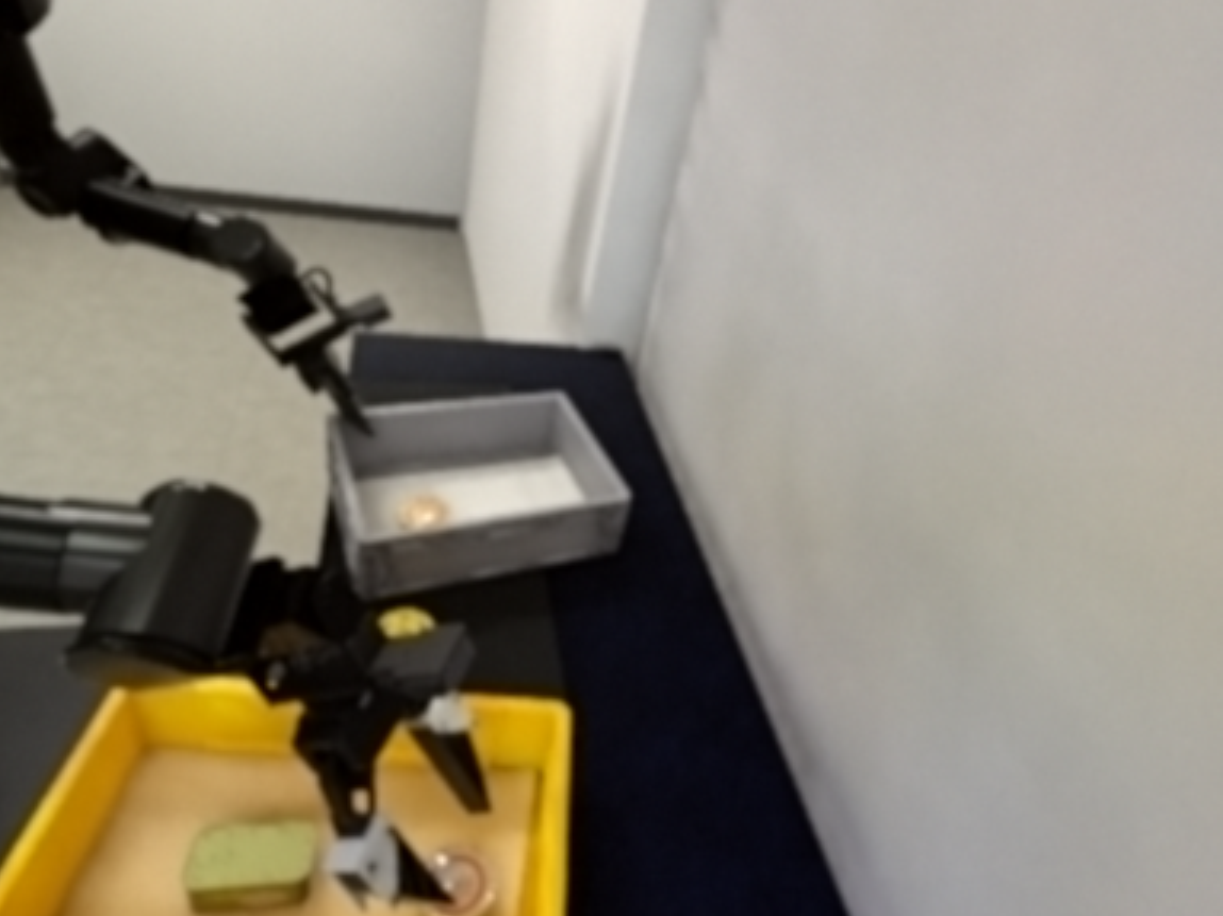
Estimate the grey rectangular box at pixel (423, 432)'s real width, not how big it looks in the image. Give it in centimeters. I'd estimate 41.2 cm.
Find the depth of the green rectangular tin at pixel (237, 850). Give it in centimeters. Looks like 72.2 cm.
Find the depth of the grey rectangular box at pixel (423, 432). Give it in centimeters. It's about 129.1 cm away.
